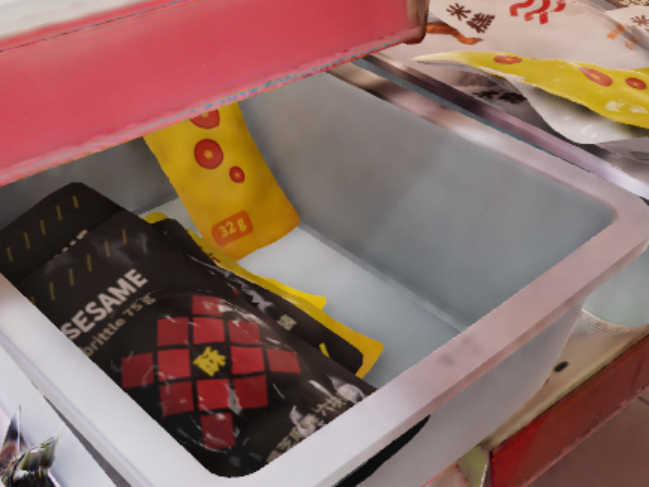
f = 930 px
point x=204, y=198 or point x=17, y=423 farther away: point x=204, y=198
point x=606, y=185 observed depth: 46 centimetres
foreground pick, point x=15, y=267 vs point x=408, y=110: point x=15, y=267
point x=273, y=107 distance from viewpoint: 61 centimetres
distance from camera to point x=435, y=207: 53 centimetres
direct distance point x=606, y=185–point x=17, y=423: 30 centimetres
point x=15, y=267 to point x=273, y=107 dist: 22 centimetres
